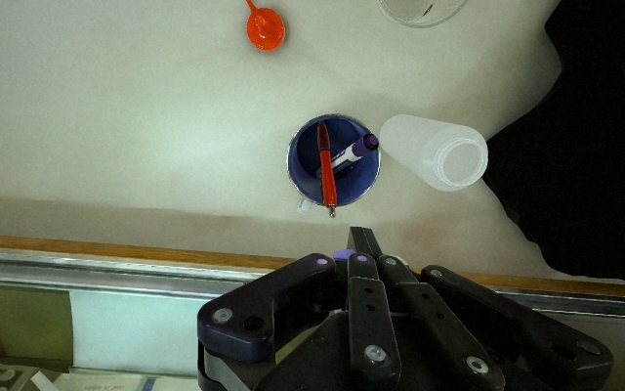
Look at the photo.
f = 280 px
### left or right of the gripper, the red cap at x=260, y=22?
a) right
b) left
b) left

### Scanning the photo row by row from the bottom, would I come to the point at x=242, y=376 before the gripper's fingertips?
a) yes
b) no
a) yes

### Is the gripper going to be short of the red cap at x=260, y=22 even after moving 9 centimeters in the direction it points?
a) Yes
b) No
a) Yes

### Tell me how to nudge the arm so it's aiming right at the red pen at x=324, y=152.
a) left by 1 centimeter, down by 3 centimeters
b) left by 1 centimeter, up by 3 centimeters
b) left by 1 centimeter, up by 3 centimeters

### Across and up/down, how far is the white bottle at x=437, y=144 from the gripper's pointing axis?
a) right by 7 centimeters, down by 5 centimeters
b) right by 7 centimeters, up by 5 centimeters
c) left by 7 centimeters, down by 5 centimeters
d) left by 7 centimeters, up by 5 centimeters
b) right by 7 centimeters, up by 5 centimeters

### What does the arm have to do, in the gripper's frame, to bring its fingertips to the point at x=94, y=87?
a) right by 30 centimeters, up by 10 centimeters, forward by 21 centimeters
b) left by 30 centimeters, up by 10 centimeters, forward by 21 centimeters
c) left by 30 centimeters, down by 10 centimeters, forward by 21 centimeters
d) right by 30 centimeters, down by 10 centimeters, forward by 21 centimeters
b) left by 30 centimeters, up by 10 centimeters, forward by 21 centimeters

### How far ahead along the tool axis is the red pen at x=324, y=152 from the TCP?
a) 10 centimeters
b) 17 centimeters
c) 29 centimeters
b) 17 centimeters

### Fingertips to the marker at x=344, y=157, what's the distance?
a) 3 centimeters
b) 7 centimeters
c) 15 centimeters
c) 15 centimeters

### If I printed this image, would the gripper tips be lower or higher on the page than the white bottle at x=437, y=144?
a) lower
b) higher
a) lower

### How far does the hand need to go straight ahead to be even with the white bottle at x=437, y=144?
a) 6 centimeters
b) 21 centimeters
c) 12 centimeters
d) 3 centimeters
a) 6 centimeters

